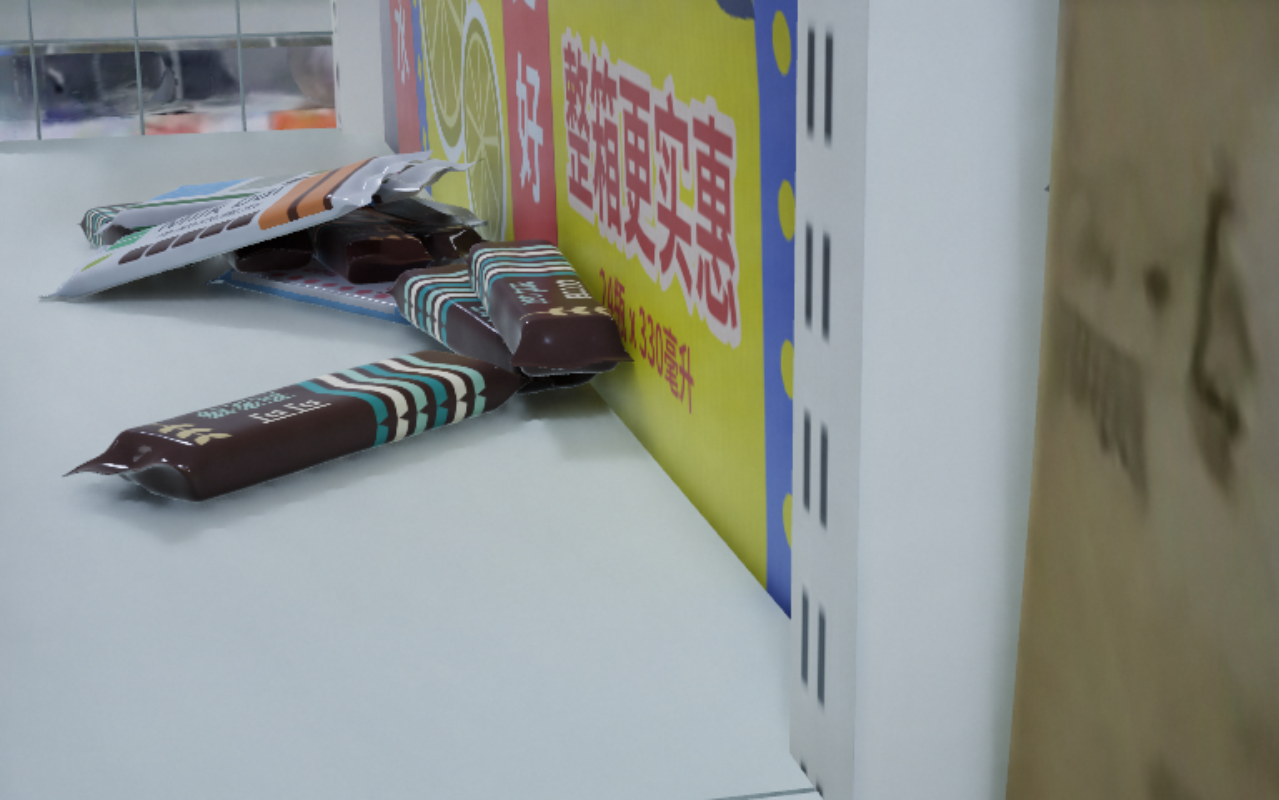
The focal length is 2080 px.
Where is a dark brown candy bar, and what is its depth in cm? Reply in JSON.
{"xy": [430, 384], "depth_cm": 59.3}
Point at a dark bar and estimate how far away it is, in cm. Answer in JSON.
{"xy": [560, 310], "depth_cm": 60.3}
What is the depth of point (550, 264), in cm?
65.3
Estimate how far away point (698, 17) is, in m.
0.485
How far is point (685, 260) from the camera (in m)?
0.522
